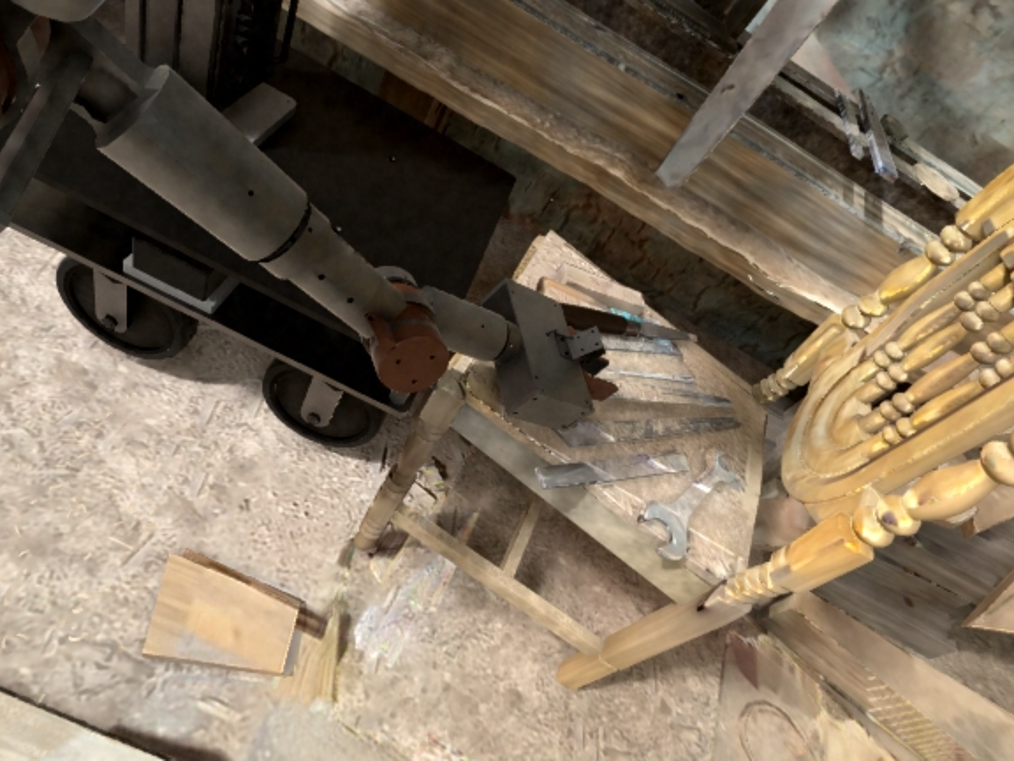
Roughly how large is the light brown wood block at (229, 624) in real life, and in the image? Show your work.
Real size ≈ 16.9 cm
Edges: (155, 604), (290, 641)
Apparent size = √((290 - 155)² + (641 - 604)²) = 140 px
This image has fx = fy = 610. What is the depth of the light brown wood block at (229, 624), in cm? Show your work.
Depth = focal length · real size / apparent size = 610 · 16.9 / 140 = 73.6 cm
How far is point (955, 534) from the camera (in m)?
1.210
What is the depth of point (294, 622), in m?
0.810
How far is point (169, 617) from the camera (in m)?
0.752
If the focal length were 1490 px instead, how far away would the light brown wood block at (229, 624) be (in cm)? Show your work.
Depth = focal length · real size / apparent size = 1490 · 16.9 / 140 = 179.9 cm
